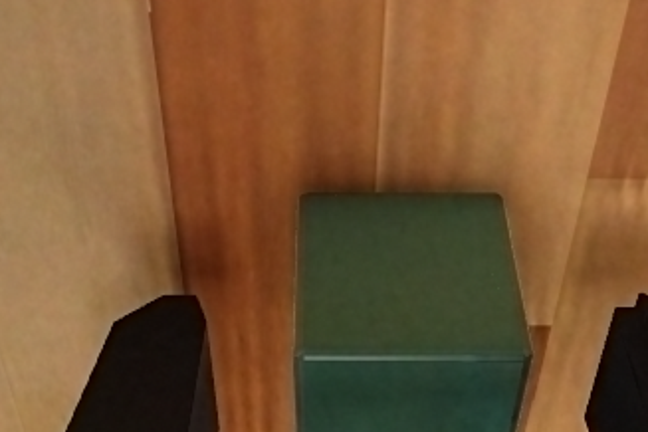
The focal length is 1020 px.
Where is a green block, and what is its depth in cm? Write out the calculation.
Pixel: (438, 373)
Opposite edges: (293, 338), (530, 338)
Apparent size = 530 - 293 = 237 px
True size ~ 2.9 cm
Distance from the camera = focal length * true size / apparent size = 1020 * 2.9 / 237 = 12.5 cm
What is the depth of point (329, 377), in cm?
12.5
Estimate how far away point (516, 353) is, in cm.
12.3
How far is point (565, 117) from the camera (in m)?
0.137
